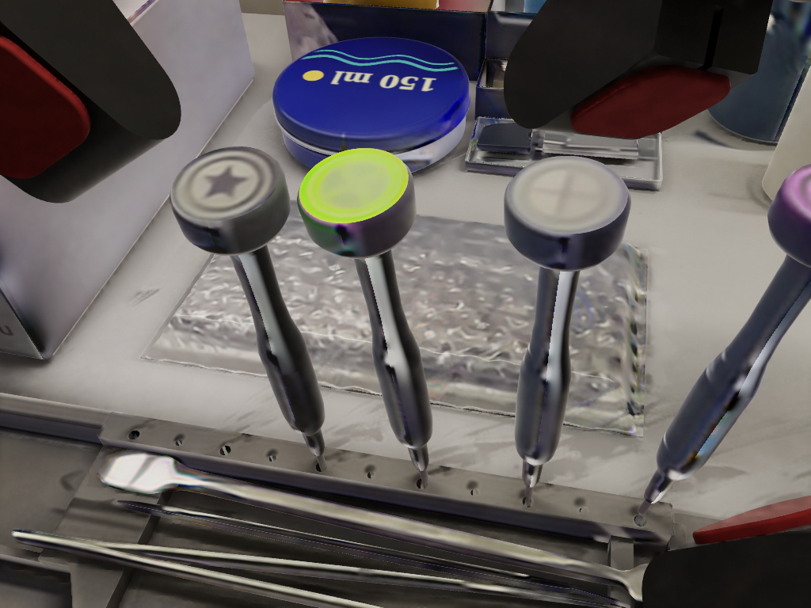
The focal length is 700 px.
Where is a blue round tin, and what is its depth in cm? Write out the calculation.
Position in the image: (348, 109)
Endpoints: (272, 96), (470, 96)
Size in pixels = 470 - 272 = 198 px
Real size: about 9.3 cm
Distance = focal length * real size / size in pixels = 700 * 9.3 / 198 = 32.9 cm
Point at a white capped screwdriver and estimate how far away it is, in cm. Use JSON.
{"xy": [557, 198], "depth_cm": 10.9}
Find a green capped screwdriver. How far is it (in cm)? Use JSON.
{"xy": [368, 207], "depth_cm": 11.1}
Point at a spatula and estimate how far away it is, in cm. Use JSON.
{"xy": [143, 466], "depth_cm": 21.1}
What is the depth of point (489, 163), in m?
0.321
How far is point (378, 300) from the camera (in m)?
0.133
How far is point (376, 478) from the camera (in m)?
0.202
